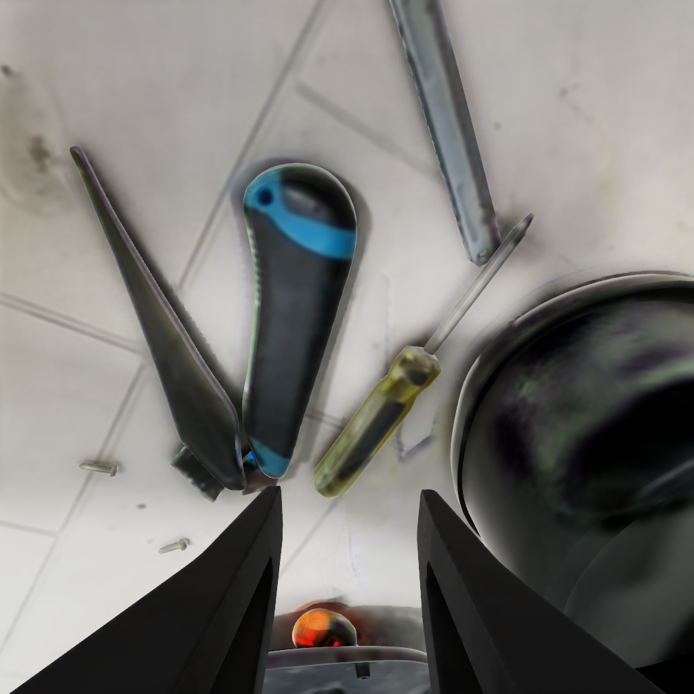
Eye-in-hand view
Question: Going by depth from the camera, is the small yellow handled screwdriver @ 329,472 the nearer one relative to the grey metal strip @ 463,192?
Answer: no

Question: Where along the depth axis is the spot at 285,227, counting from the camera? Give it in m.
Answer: 0.185 m

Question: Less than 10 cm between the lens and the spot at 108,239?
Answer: no

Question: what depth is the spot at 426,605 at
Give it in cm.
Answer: 10.2 cm

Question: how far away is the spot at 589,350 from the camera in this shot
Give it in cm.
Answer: 20.0 cm

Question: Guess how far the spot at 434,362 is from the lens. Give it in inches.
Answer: 9.0 in

